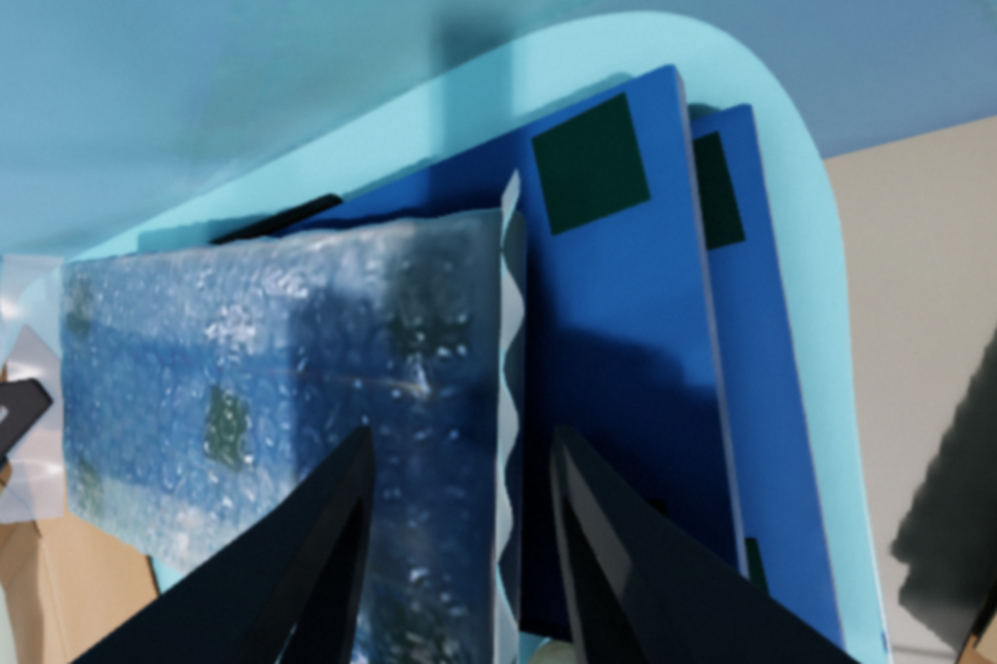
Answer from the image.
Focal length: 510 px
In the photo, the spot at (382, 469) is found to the left of the gripper.
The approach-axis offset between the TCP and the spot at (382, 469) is 1.0 centimetres.
